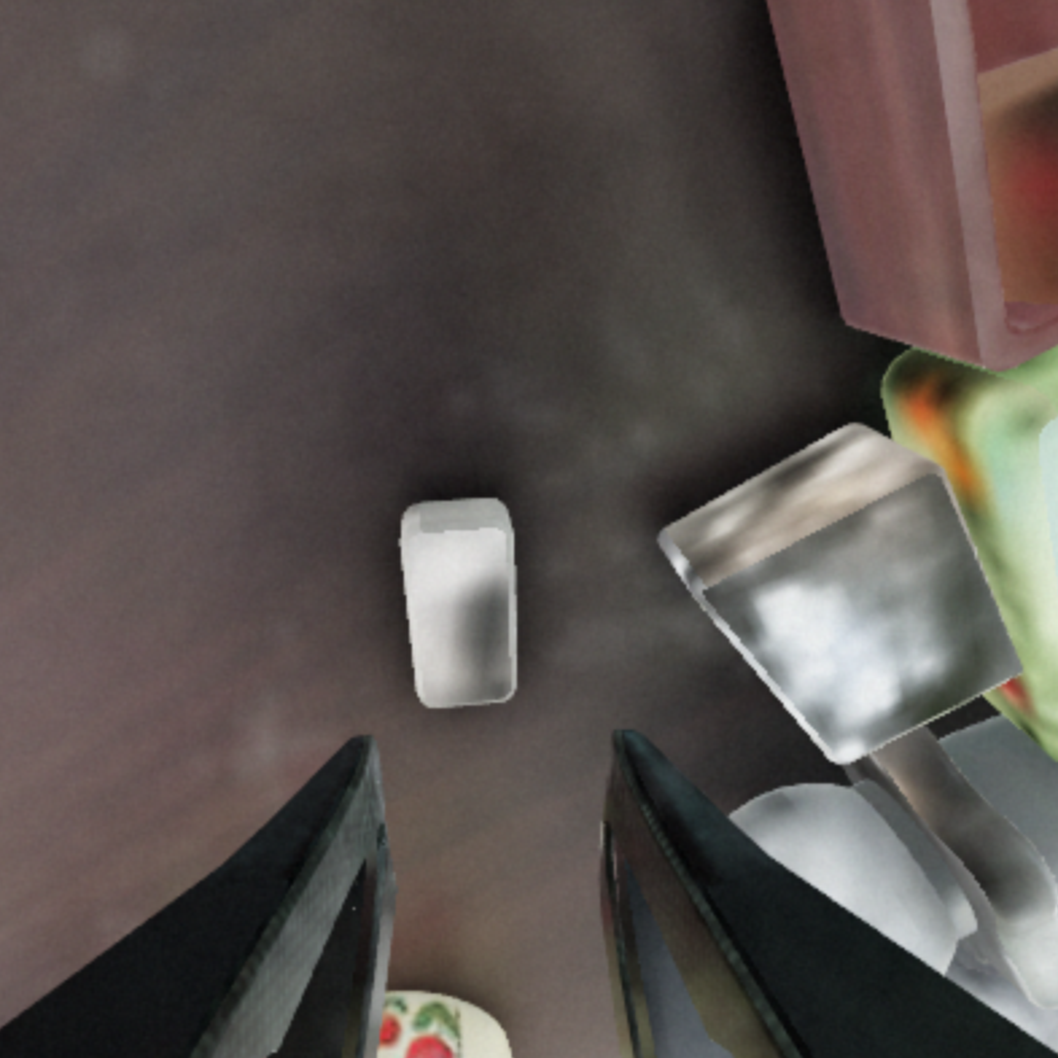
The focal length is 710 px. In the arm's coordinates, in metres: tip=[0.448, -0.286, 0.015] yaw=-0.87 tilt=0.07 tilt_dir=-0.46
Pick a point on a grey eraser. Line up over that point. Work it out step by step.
Grey eraser: pixel (456, 598)
Going straight down, the gripper lands at: (471, 608)
Gap right in the image: about -0.003 m
Gap up in the image: about 0.003 m
Image right, in the arm's axes = (cos(yaw), sin(yaw)) = (cos(-0.87), sin(-0.87)) = (0.645, -0.764)
Image up, in the arm's axes = (-sin(yaw), cos(yaw)) = (0.764, 0.645)
Move = gap right * image right + gap up * image up = -0.003 * (0.645, -0.764) + 0.003 * (0.764, 0.645) = (0.000, 0.004) m
Goal = tip + move = (0.448, -0.286) + (0.000, 0.004) = (0.448, -0.282) m
Distance to move = sqrt(0.000^2 + 0.004^2) = 0.004 m
Already lined up (within 0.02 m)? 0.004 < 0.02, so yes
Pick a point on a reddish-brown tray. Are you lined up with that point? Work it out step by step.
Reddish-brown tray: pixel (881, 149)
Going straight down, the gripper lands at: (471, 608)
Gap right in the image: about 0.057 m
Gap up in the image: about 0.072 m
Image right, in the arm's axes = (cos(yaw), sin(yaw)) = (cos(-0.87), sin(-0.87)) = (0.645, -0.764)
Image up, in the arm's axes = (-sin(yaw), cos(yaw)) = (0.764, 0.645)
Move = gap right * image right + gap up * image up = 0.057 * (0.645, -0.764) + 0.072 * (0.764, 0.645) = (0.092, 0.003) m
Goal = tip + move = (0.448, -0.286) + (0.092, 0.003) = (0.540, -0.283) m
Distance to move = sqrt(0.092^2 + 0.003^2) = 0.092 m
Lined up (within 0.02 m)? 0.092 >= 0.02, so no
